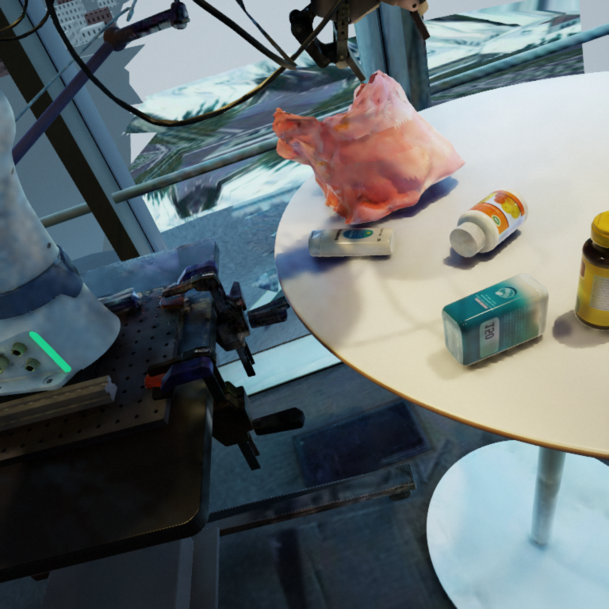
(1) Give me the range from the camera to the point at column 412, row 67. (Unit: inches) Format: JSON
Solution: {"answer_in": 56.1}
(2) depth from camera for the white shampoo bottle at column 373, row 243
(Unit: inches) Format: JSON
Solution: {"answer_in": 25.4}
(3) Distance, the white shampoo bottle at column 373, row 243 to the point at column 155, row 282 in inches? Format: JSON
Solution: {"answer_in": 17.2}
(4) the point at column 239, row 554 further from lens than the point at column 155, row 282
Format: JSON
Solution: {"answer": true}
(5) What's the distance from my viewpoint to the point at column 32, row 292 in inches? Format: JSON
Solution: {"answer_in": 24.2}
